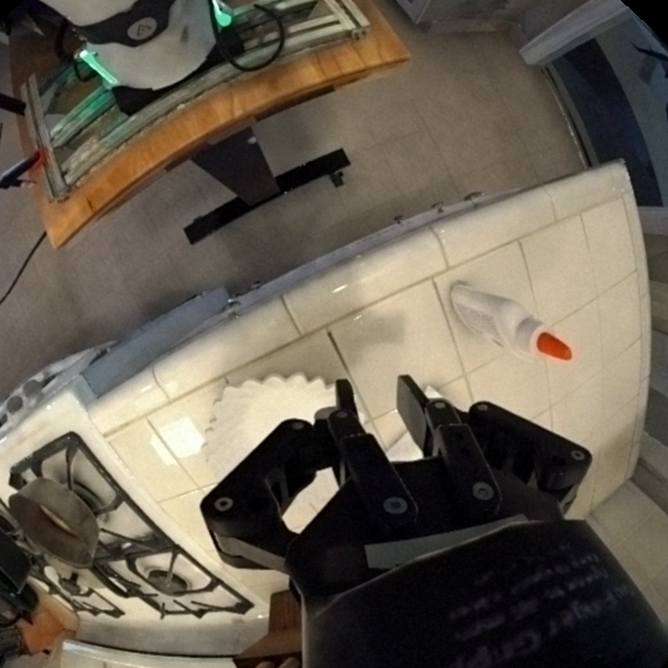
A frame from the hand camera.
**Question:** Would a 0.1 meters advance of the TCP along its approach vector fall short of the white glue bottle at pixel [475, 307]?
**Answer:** no

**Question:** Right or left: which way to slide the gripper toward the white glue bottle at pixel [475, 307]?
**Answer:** right

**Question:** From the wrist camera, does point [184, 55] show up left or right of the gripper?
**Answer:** left

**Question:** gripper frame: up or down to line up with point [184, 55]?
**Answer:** up

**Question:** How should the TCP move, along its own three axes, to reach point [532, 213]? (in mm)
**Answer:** right 200 millimeters, up 133 millimeters and forward 130 millimeters

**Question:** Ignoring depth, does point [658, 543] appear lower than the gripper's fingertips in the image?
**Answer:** yes

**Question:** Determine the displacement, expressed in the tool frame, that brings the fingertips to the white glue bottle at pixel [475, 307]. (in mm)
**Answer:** right 101 millimeters, up 36 millimeters and forward 77 millimeters

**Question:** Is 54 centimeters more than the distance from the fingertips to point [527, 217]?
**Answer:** yes

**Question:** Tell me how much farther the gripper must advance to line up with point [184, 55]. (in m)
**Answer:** 0.158 meters

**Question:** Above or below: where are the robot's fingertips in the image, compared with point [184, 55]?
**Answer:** below

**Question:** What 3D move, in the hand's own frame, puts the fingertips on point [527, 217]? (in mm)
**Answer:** right 193 millimeters, up 128 millimeters and forward 130 millimeters

